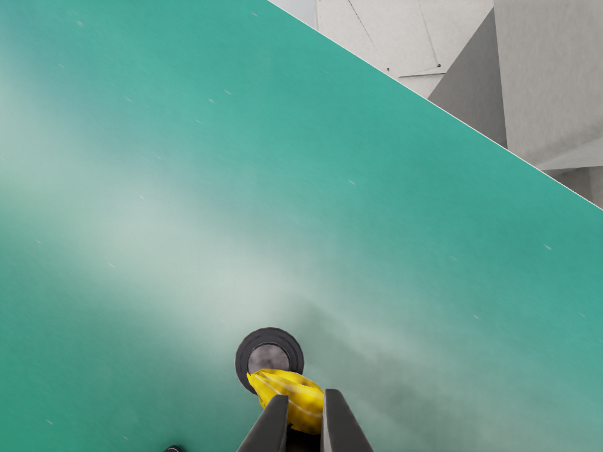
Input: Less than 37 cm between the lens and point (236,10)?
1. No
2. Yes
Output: 2.
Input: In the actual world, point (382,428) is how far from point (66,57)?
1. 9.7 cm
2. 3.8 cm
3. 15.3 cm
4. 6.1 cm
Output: 3.
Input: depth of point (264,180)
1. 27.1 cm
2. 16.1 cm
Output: 2.
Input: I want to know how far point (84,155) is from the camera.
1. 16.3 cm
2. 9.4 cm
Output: 1.
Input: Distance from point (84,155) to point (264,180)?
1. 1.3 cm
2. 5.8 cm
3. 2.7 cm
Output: 2.
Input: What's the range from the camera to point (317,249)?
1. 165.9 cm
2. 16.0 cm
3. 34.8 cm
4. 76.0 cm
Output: 2.
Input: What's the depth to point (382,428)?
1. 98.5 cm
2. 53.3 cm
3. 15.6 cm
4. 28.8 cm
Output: 3.
